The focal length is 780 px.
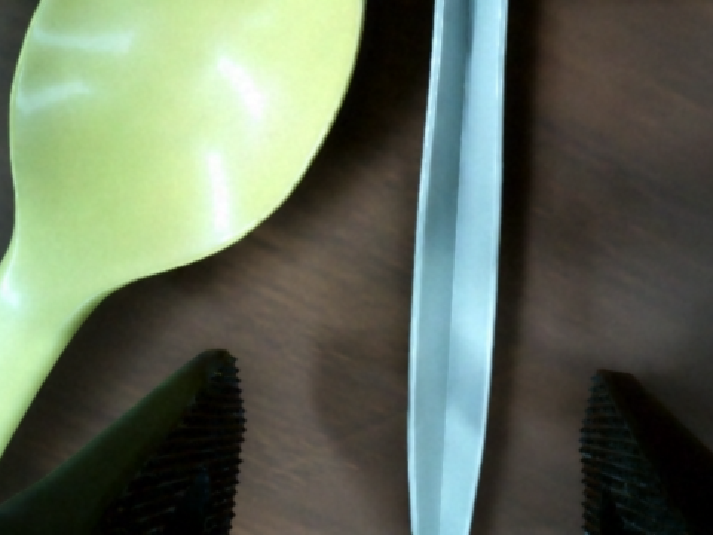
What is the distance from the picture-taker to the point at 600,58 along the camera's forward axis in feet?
0.291

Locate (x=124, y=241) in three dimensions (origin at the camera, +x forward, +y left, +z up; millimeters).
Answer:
(95, 28, 3)

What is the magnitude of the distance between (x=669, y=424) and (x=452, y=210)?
0.119ft

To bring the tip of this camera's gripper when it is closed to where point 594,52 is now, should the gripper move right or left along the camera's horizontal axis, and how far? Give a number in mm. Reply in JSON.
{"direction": "right", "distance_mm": 20}

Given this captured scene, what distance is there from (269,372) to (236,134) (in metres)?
0.038

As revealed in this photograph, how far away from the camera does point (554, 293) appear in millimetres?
103

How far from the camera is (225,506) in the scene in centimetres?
9.3

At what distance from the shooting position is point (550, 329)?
106 mm

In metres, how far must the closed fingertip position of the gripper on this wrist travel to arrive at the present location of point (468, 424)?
0.014

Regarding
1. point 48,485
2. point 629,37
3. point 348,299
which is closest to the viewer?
point 48,485

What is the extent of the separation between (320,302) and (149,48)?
39mm

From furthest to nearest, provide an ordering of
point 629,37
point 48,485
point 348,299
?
1. point 348,299
2. point 629,37
3. point 48,485

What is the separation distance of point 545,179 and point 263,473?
64mm

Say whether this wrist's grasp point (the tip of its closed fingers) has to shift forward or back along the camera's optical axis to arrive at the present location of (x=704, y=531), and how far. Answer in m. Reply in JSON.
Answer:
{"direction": "back", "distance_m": 0.042}

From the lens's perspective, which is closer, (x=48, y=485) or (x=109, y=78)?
(x=48, y=485)

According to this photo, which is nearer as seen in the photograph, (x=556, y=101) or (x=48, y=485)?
(x=48, y=485)

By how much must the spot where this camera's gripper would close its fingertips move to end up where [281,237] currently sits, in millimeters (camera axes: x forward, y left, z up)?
(3, 17, 22)

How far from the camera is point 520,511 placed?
0.122m

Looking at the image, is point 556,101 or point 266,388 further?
point 266,388

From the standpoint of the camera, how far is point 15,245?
0.095m

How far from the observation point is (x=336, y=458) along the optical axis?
0.121 m

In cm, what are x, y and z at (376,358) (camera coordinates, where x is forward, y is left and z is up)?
(11.1, -0.3, -1.3)

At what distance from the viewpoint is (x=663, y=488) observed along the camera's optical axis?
0.066 metres

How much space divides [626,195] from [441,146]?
0.081ft

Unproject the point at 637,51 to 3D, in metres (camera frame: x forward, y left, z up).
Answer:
(0.088, -0.032, 0.025)

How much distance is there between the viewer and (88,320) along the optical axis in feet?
0.372

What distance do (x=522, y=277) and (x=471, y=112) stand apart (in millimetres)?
25
